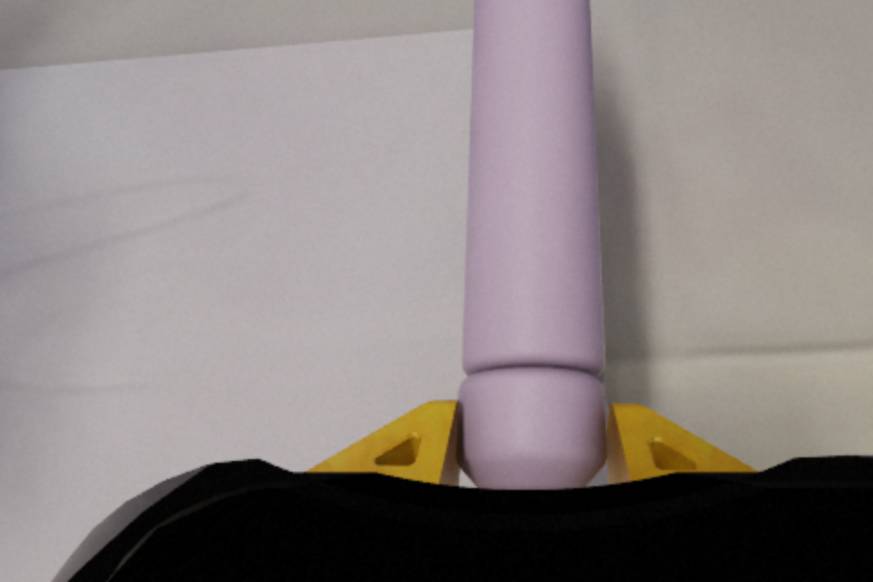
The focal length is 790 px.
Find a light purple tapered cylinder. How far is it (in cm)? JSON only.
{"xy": [521, 255], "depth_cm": 11.5}
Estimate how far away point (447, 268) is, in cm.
24.5
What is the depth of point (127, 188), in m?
0.27
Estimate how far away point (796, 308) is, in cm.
23.5
